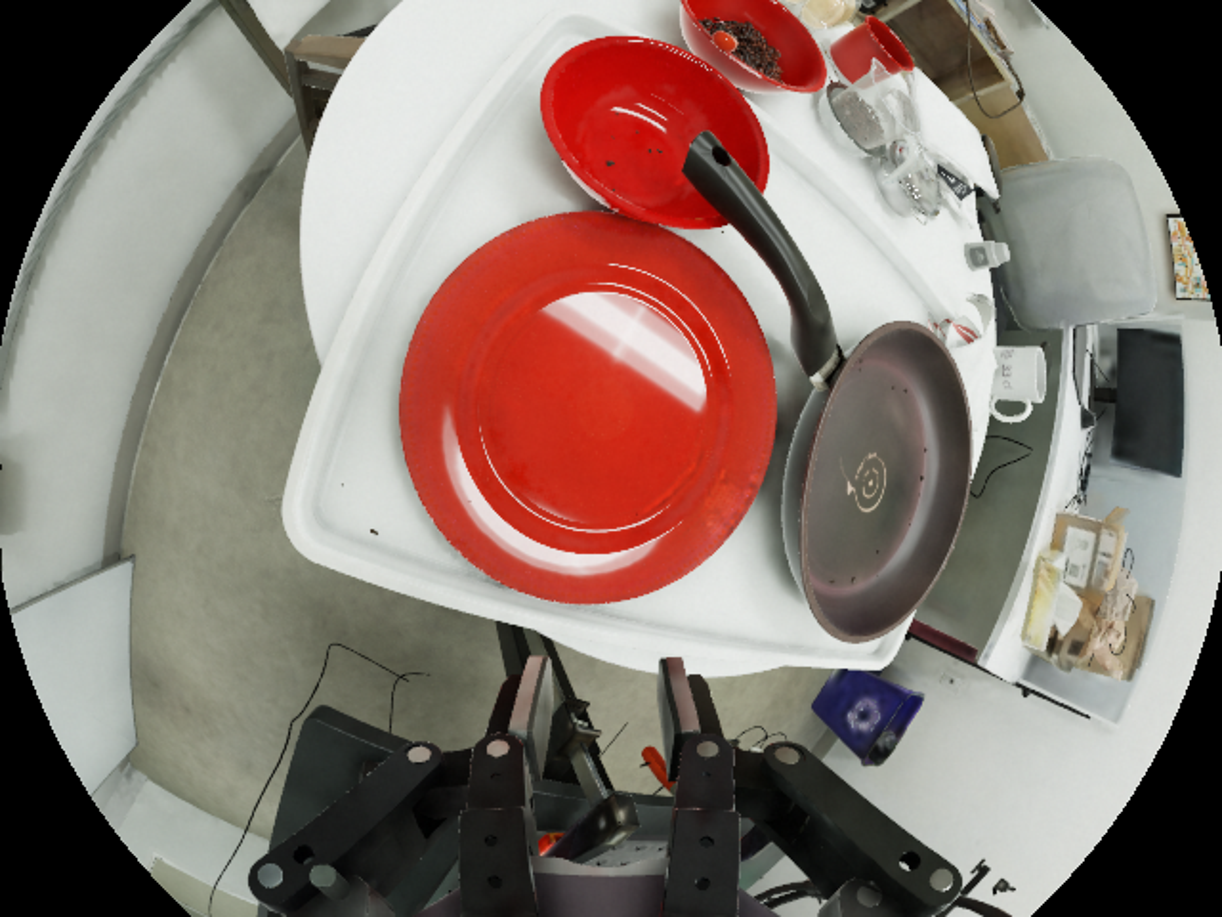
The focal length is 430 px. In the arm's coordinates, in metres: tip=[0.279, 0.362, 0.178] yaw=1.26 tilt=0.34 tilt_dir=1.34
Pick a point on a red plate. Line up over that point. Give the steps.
Red plate: pixel (610, 446)
Going straight down, the gripper lands at: (532, 541)
Error right in the picture ≈ 0.055 m
Error up in the picture ≈ 0.058 m
Picture right, in the arm's axes = (cos(yaw), sin(yaw)) = (cos(1.26), sin(1.26)) = (0.306, 0.952)
Picture up, in the arm's axes = (-sin(yaw), cos(yaw)) = (-0.952, 0.306)
Move = error right × picture right + error up × picture up = 0.055 × (0.306, 0.952) + 0.058 × (-0.952, 0.306) = (-0.038, 0.070) m
New position = tip + move = (0.279, 0.362) + (-0.038, 0.070) = (0.241, 0.432) m
Length of the move = √((-0.038)² + 0.070²) = 0.080 m
Lined up to begin with (within 0.02 m)? 0.080 ≥ 0.02, so no
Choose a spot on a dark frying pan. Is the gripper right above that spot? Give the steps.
Dark frying pan: pixel (842, 486)
Going straight down, the gripper lands at: (532, 541)
Error right in the picture ≈ 0.290 m
Error up in the picture ≈ 0.010 m
Picture right, in the arm's axes = (cos(yaw), sin(yaw)) = (cos(1.26), sin(1.26)) = (0.306, 0.952)
Picture up, in the arm's axes = (-sin(yaw), cos(yaw)) = (-0.952, 0.306)
Move = error right × picture right + error up × picture up = 0.290 × (0.306, 0.952) + 0.010 × (-0.952, 0.306) = (0.079, 0.279) m
New position = tip + move = (0.279, 0.362) + (0.079, 0.279) = (0.358, 0.641) m
Length of the move = √(0.079² + 0.279²) = 0.290 m
Lined up (within 0.02 m)? 0.290 ≥ 0.02, so no
